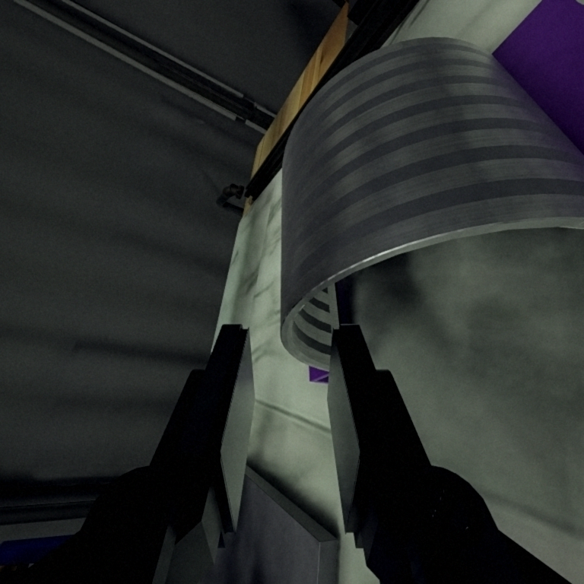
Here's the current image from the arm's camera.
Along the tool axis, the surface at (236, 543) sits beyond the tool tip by 24 mm.
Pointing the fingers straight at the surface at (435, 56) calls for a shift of 47 mm right and 85 mm up.
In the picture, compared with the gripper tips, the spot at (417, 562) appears lower.
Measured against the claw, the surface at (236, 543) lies left.
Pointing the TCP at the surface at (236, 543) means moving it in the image down.
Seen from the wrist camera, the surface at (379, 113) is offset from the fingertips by 26 mm right.
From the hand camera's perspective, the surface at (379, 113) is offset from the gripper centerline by 68 mm up.
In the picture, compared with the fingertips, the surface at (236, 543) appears lower.
